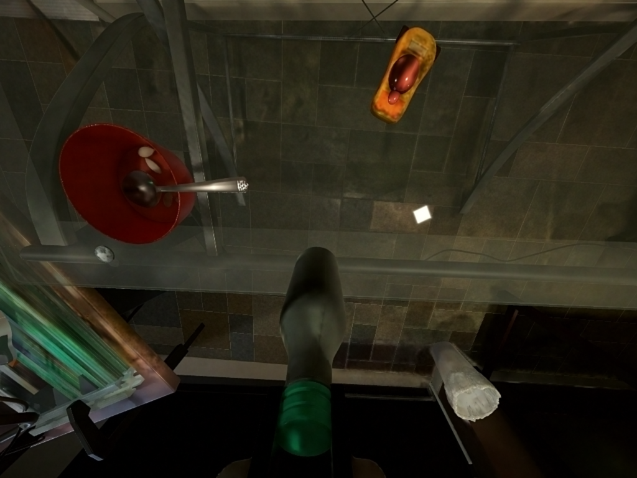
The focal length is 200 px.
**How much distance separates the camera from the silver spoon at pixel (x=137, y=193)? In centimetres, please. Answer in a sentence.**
From the viewpoint of this photo, the silver spoon at pixel (x=137, y=193) is 24.8 cm away.

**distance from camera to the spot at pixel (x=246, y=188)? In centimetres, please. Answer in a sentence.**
Seen from the camera, the spot at pixel (x=246, y=188) lies at a depth of 17.3 cm.

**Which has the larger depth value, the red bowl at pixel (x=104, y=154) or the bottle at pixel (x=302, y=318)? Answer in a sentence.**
From the camera's viewpoint, the farther of the red bowl at pixel (x=104, y=154) and the bottle at pixel (x=302, y=318) is the red bowl.

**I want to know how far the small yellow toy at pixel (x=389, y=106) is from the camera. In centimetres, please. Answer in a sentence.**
The distance between the camera and the small yellow toy at pixel (x=389, y=106) comes out to 19.8 cm.

